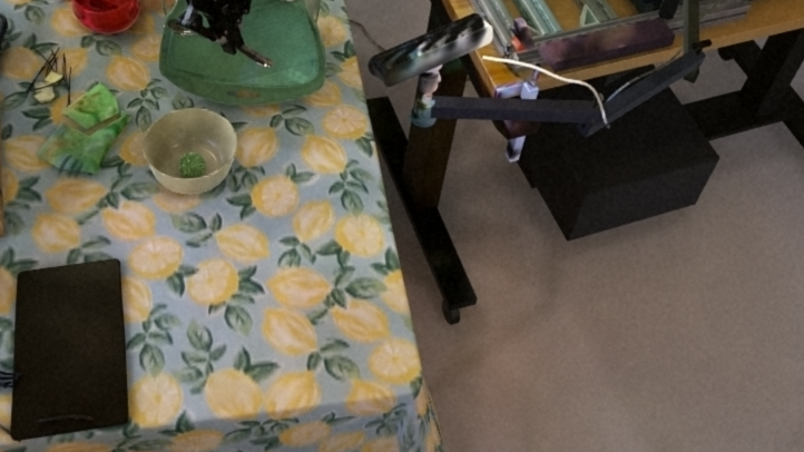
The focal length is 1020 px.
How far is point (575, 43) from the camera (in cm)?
175.6
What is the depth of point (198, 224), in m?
1.58
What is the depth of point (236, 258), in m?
1.55
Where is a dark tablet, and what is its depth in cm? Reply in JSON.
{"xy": [50, 321], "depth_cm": 144.5}
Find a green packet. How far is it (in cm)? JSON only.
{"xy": [66, 148], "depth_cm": 163.4}
